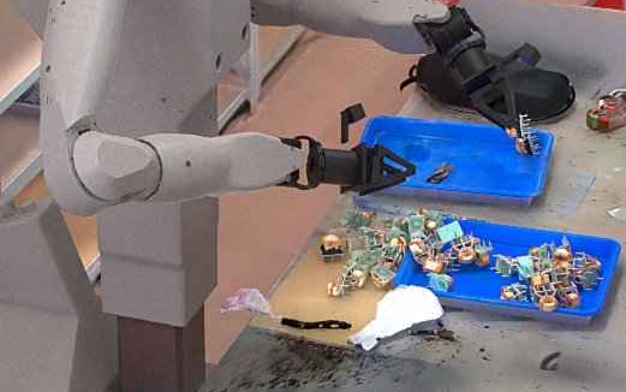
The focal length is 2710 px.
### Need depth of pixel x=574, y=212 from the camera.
approximately 4.56 meters

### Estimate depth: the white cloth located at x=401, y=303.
approximately 4.24 meters

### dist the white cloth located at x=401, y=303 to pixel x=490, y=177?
approximately 0.50 meters

